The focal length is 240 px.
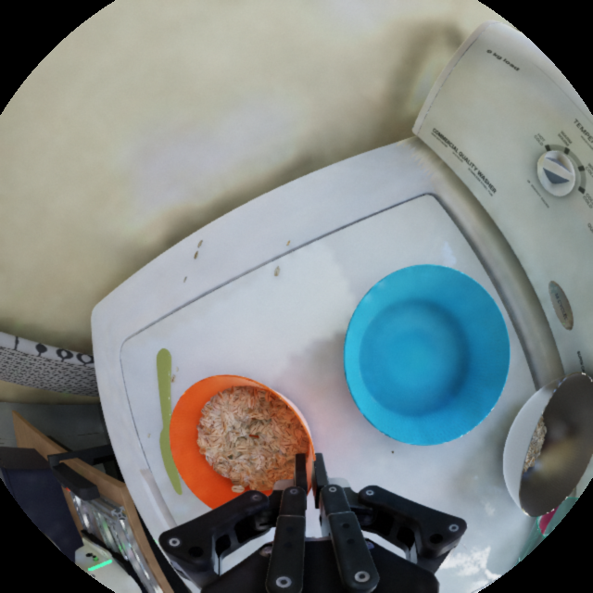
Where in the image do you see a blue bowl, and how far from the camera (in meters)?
[398, 352], 0.177 meters

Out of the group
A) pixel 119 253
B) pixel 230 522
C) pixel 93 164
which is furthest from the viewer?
pixel 119 253

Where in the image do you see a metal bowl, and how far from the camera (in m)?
[526,416], 0.101 m

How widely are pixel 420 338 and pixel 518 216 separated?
150mm

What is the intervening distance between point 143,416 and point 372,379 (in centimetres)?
26.2

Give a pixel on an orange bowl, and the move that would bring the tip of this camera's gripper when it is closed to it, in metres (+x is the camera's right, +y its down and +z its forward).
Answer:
(188,469), offset (-0.098, 0.029, 0.013)

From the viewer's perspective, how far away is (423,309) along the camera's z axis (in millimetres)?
182

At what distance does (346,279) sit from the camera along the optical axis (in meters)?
0.21

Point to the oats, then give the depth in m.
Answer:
(285, 462), 0.164 m

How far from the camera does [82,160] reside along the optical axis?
15.4 centimetres

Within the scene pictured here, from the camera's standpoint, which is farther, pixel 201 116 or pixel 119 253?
pixel 119 253

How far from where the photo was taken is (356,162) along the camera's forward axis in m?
0.24

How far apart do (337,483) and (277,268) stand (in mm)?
186

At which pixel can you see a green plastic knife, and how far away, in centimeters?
(165, 376), 21.6 centimeters

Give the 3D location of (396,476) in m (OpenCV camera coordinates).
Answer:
(0.082, 0.149, 0.147)

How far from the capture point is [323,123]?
0.820 ft

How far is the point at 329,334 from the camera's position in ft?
0.65

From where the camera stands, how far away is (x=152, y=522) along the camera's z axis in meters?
0.18

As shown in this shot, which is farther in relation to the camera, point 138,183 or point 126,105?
point 138,183

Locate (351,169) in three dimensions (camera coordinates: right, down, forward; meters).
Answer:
(0.063, -0.147, 0.244)

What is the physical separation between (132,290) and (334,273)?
272mm

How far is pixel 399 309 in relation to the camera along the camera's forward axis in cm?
18.6
